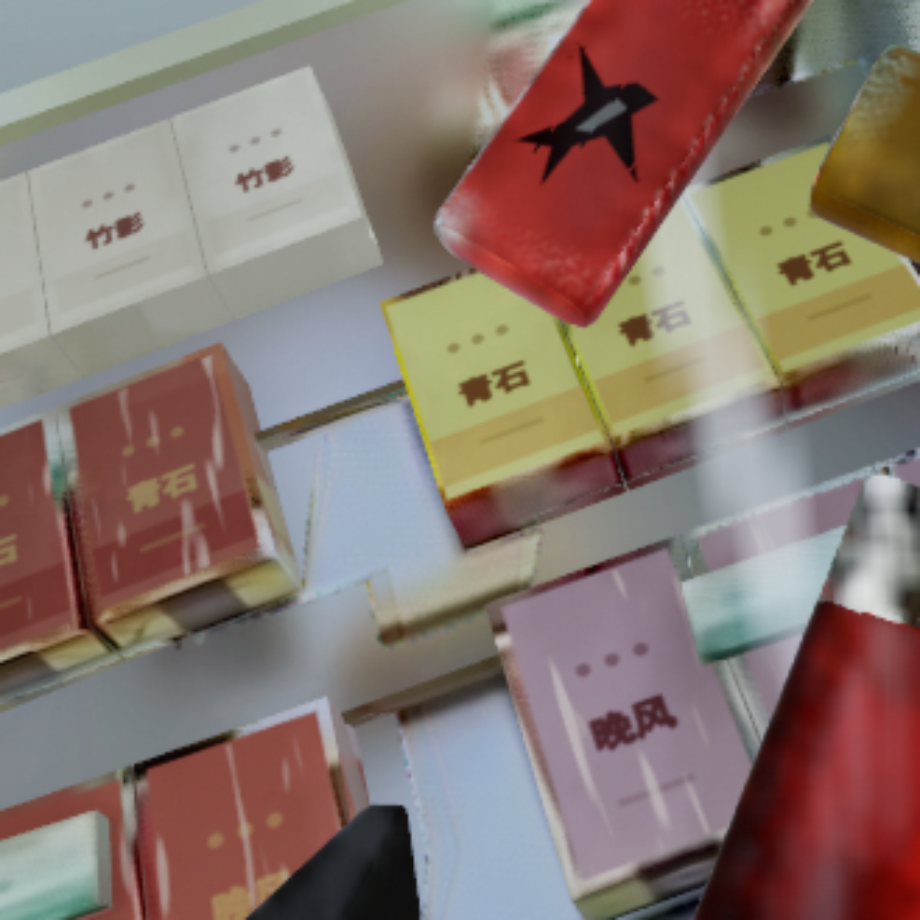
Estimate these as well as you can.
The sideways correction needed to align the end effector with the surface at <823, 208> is 14 mm to the right.
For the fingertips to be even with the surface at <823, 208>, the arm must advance 87 mm.
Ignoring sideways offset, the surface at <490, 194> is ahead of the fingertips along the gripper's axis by 84 mm.
